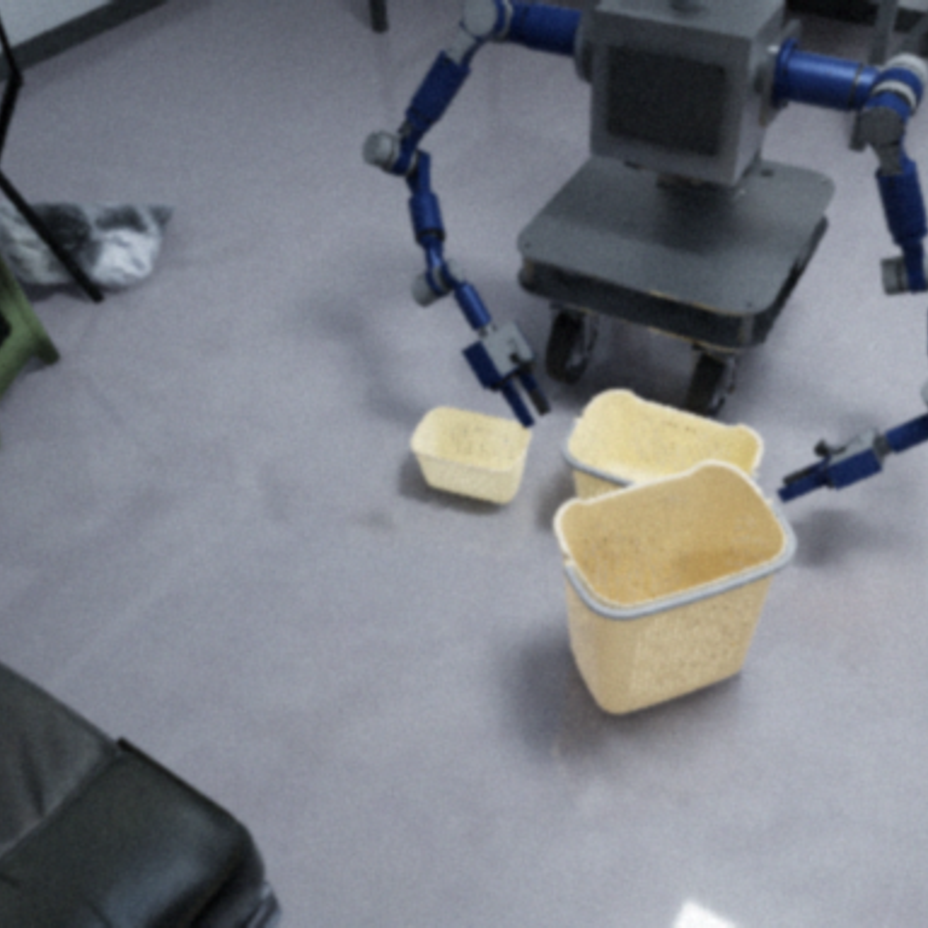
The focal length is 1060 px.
Question: i need the depth for the grey-white bag seen at (109, 235)
Answer: 2.61 meters

Question: Confirm or deny: the large cream basket seen at (624, 665) is wider than 0.8 meters. True or false?
Answer: False

Question: What's the minimum gripper opening that fits around the small cream basket seen at (503, 474)?
Answer: 0.16 meters

